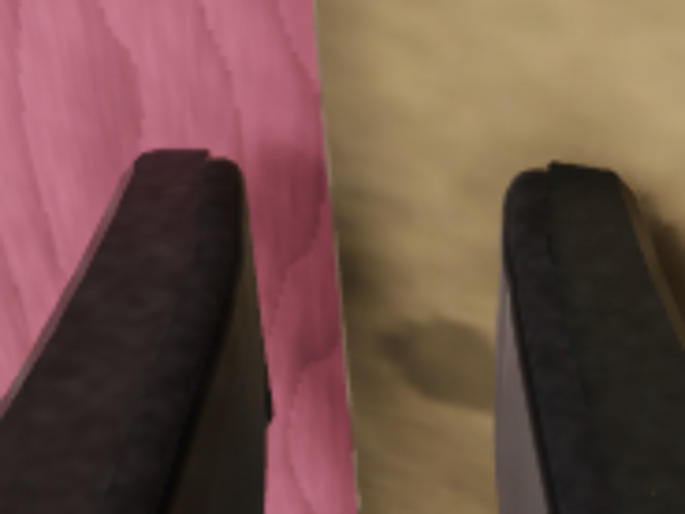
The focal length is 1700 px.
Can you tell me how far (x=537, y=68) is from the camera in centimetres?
8.1

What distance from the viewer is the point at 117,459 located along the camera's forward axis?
0.068 m

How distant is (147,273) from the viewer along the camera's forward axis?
0.253 feet

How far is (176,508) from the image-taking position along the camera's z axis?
0.224 ft

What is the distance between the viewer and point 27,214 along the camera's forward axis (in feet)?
0.372

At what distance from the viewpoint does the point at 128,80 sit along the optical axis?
0.100 m

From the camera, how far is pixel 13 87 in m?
0.104

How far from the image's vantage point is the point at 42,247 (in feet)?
0.379

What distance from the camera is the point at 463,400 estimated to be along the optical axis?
10.4 cm
